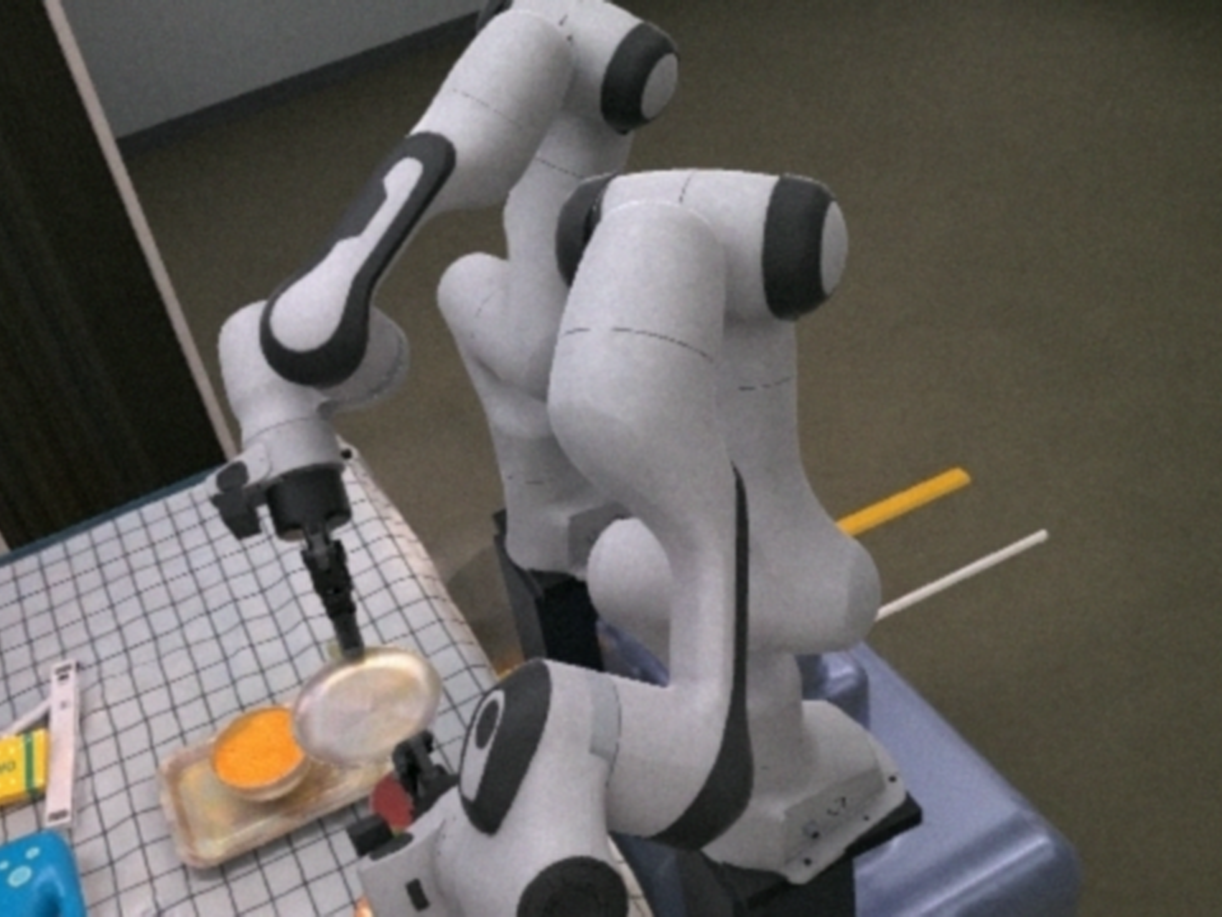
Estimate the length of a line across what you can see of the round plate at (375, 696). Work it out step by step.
Physical size ≈ 13.8 cm
Edges: (303, 752), (427, 658)
Size in pixels = √((427 − 303)² + (752 − 658)²) = 156 px
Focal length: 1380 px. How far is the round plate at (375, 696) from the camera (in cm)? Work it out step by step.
Distance from the camera = focal length × physical size / size in pixels = 1380 × 13.8 / 156 = 122.1 cm
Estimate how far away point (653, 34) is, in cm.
134.5
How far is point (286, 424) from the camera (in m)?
1.285
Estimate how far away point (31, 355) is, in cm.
224.3
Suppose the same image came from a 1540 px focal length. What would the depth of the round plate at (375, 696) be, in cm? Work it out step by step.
Distance from the camera = focal length × physical size / size in pixels = 1540 × 13.8 / 156 = 136.2 cm
